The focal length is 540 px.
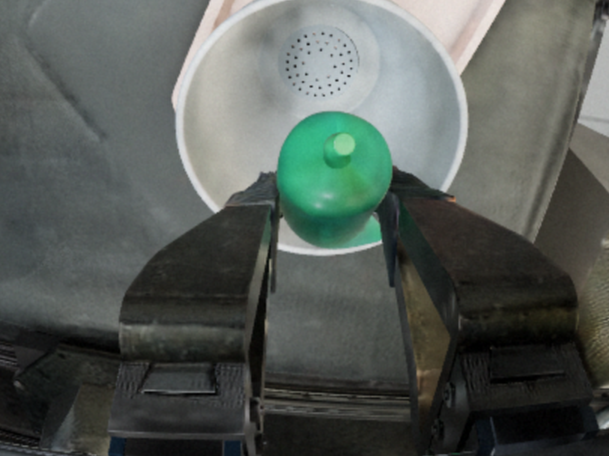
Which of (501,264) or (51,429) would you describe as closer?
(501,264)

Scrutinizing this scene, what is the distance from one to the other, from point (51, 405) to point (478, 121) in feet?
1.403

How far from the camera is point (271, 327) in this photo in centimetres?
44.1

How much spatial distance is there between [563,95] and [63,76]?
331 millimetres

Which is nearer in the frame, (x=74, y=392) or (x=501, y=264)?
(x=501, y=264)

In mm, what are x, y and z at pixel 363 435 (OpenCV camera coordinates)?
(58, 214, 529)

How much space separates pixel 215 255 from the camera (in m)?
0.099

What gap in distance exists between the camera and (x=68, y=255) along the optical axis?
0.405 meters

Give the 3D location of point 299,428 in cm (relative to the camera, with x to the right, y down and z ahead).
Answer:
(-0.5, 20.1, 52.2)

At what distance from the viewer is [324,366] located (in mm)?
467

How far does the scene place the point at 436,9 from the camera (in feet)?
0.969

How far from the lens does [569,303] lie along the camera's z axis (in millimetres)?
79

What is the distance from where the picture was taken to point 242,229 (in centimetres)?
11.2

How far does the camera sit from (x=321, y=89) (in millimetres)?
319

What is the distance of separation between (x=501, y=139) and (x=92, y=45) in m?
0.275

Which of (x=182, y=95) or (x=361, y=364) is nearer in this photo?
(x=182, y=95)
